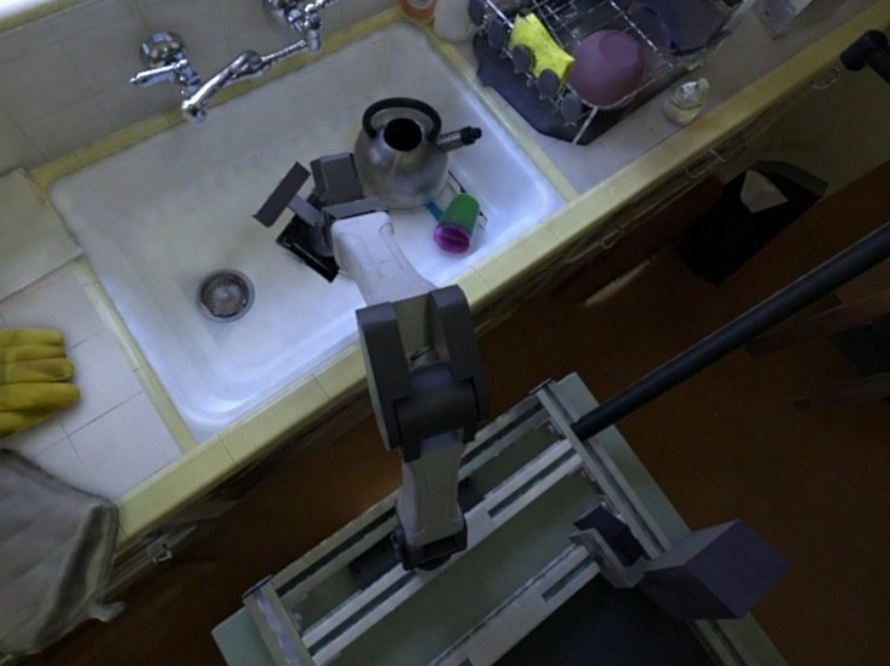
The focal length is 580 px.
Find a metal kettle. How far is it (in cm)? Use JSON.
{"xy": [401, 138], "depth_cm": 120.8}
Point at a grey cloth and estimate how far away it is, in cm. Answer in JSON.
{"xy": [17, 576], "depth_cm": 69.4}
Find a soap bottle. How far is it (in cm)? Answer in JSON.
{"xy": [421, 0], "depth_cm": 105.2}
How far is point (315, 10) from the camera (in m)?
0.85
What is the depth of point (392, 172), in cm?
106.3
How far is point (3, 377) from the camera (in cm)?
76.8
